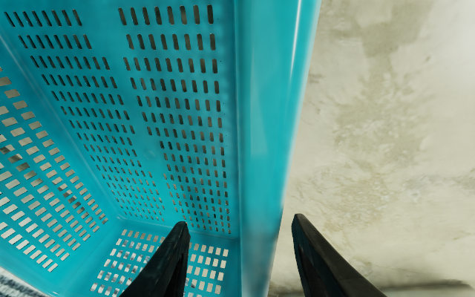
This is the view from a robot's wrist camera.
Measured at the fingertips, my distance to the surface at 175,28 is 13.1 cm.
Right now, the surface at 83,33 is 17.6 cm from the gripper tips.
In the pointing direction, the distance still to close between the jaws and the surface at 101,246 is 9.9 cm.
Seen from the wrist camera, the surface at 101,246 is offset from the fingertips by 19.2 cm to the left.
